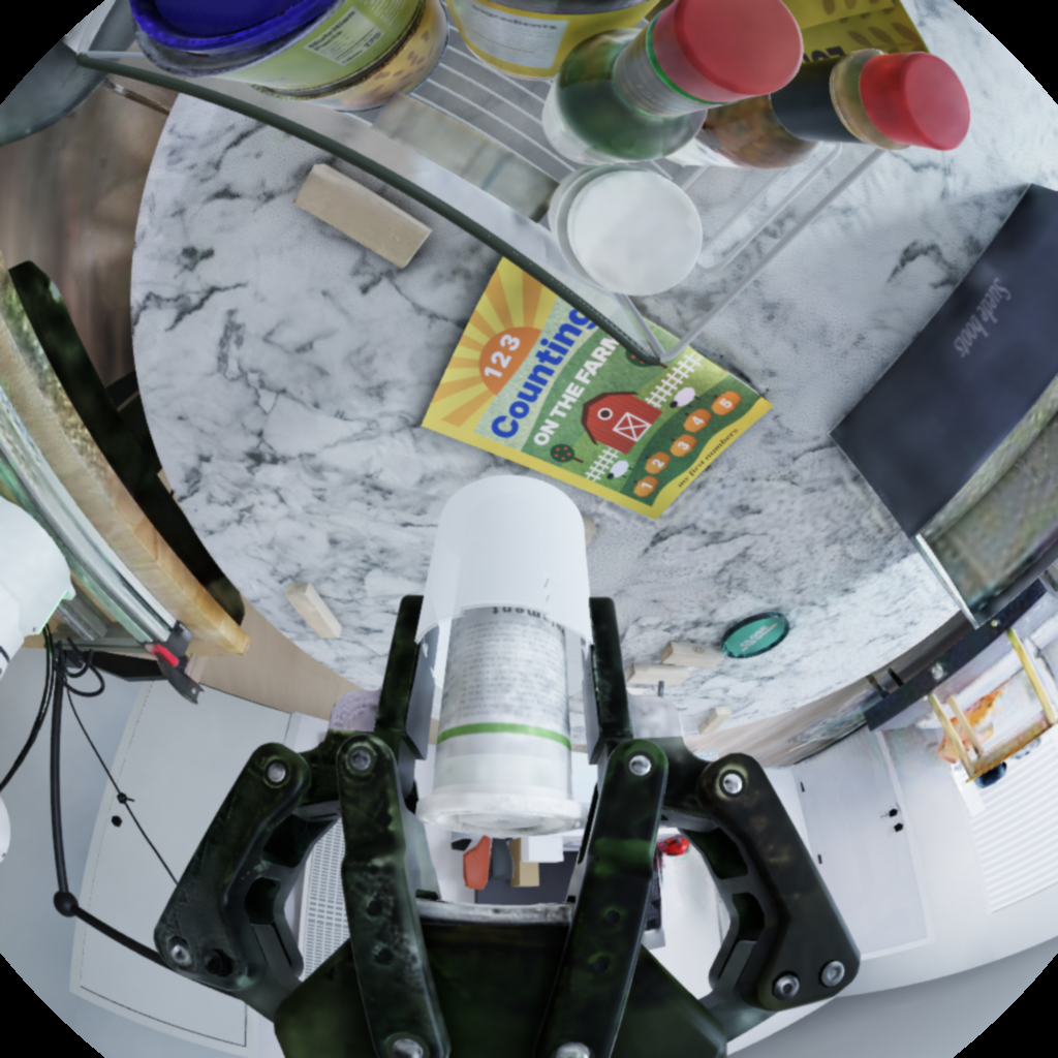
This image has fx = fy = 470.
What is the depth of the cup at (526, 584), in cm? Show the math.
True size ≈ 3.9 cm
Opposite edges: (426, 579), (588, 588)
Size in pixels = √((588 − 426)² + (588 − 579)²) = 162 px
Distance from the camera = focal length × true size ÷ size in pixels = 470 × 3.9 ÷ 162 = 11.3 cm
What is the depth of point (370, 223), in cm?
19.6
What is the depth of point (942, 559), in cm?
37.4
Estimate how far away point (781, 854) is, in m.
0.063
